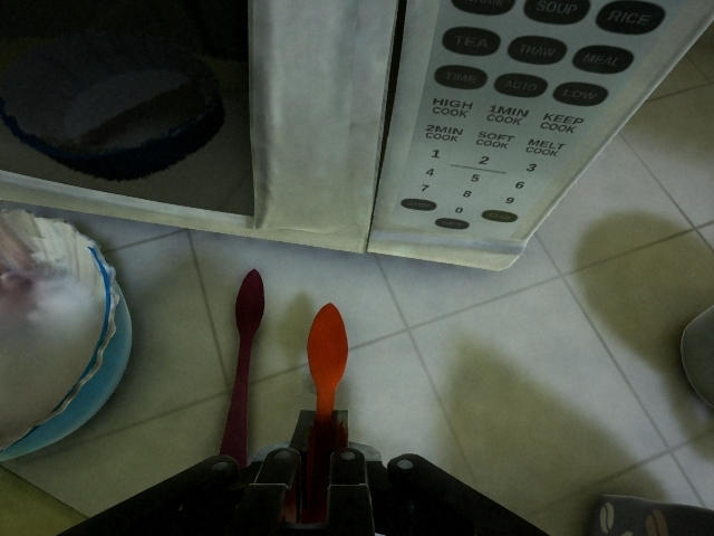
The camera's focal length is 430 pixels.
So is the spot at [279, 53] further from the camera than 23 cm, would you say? No.
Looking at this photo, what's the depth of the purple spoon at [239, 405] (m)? About 0.227 m from the camera.
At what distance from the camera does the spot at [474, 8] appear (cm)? Somewhere near 11.2 cm.
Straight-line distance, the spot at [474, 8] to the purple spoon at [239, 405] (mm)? roughly 204 mm
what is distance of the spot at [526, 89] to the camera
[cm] Its depth is about 13.3 cm.
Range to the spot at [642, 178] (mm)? The depth is 310 mm.
